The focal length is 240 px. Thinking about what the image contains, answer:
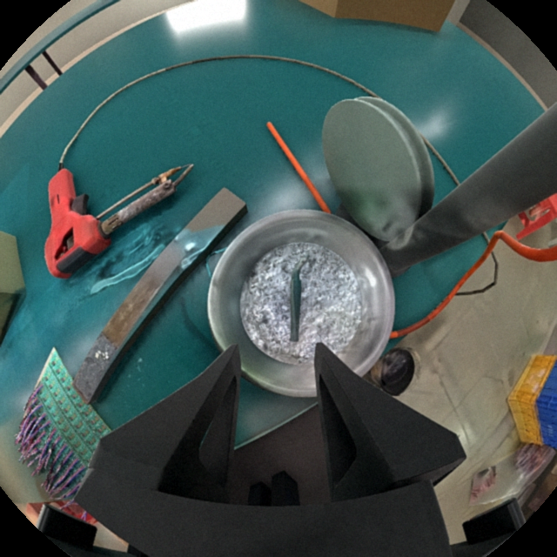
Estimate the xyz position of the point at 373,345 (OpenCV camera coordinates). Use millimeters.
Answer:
(70, 49, 162)

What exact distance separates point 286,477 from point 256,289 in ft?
2.492

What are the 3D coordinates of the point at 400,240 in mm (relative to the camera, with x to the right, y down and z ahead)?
(79, -25, 140)

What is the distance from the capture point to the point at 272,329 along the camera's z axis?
180 mm

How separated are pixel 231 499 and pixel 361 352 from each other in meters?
0.896

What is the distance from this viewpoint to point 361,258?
7.01 inches

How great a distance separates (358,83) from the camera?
0.233 metres

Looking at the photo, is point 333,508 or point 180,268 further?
point 180,268

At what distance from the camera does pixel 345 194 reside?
191mm

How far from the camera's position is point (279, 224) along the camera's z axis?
175mm

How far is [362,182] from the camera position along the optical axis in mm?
155

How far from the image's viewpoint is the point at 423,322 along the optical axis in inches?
7.23

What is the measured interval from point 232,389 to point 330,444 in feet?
0.152

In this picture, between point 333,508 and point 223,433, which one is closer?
point 333,508

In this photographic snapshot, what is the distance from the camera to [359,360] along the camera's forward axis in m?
0.162

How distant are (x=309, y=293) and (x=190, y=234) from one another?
108 millimetres

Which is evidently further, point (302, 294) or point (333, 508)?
point (302, 294)
